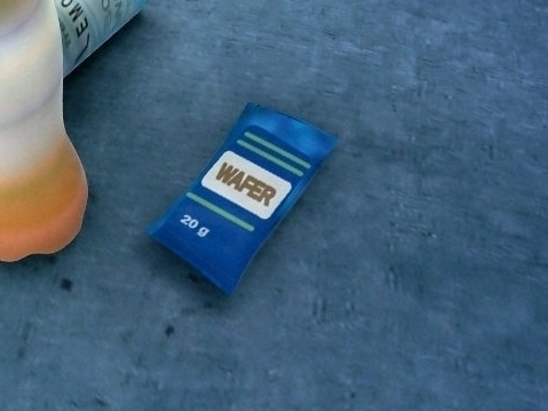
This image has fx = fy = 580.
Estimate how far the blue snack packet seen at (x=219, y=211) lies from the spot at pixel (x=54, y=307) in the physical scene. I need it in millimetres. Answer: 104mm
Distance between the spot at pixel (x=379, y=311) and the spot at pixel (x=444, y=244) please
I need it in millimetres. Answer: 68mm
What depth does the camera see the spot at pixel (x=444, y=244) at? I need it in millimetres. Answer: 371mm
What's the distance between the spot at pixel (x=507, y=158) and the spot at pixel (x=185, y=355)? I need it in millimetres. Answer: 264mm
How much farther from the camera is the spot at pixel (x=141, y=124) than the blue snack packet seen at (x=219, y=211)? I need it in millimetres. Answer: 49mm
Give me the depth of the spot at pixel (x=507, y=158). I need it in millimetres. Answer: 417mm
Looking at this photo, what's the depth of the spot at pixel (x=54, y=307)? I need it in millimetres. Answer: 304mm
